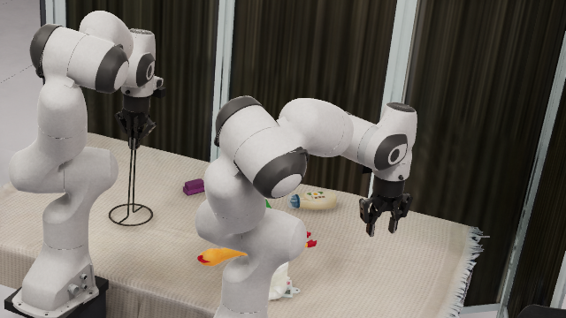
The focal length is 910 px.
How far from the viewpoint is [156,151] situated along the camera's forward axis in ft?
10.127

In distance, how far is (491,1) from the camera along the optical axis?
9.557ft

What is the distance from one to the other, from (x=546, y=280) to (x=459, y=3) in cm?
94.2

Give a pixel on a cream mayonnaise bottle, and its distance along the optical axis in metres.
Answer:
(317, 199), 2.808 metres

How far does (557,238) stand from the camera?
2.906m

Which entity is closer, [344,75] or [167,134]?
[344,75]

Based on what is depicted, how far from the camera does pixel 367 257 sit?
2.615 m

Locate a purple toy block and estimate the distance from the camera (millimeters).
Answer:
(189, 189), 2833 millimeters

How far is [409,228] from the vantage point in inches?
109.38

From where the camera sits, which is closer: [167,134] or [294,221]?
[294,221]

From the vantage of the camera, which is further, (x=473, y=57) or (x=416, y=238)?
(x=473, y=57)

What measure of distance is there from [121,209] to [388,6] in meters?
1.051

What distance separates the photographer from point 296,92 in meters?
3.131

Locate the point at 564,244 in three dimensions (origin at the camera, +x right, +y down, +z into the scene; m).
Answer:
(0.867, 0.263, 2.808)

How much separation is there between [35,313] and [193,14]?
126.9cm

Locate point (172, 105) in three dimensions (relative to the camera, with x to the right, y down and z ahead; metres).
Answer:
(-0.393, -0.191, 3.257)

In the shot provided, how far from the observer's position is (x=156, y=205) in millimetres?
2773

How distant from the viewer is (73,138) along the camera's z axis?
79.81 inches

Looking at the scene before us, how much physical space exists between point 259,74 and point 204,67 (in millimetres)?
197
